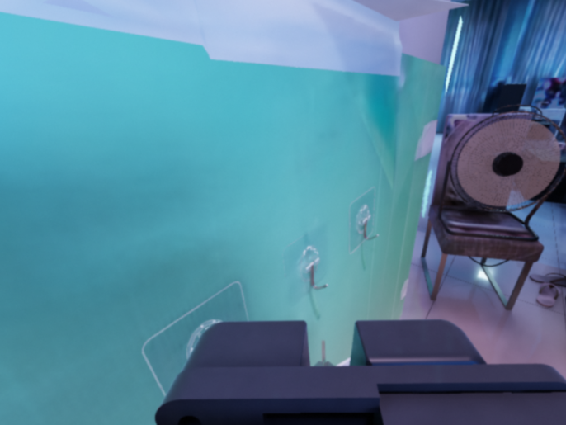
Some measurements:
the fan at x=517, y=165 distance to camera = 111.6 cm
the spot at pixel x=282, y=53 vs the spot at pixel x=209, y=403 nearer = The spot at pixel x=209, y=403
nearer item, the spot at pixel x=425, y=1 vs the spot at pixel x=425, y=276 = The spot at pixel x=425, y=1
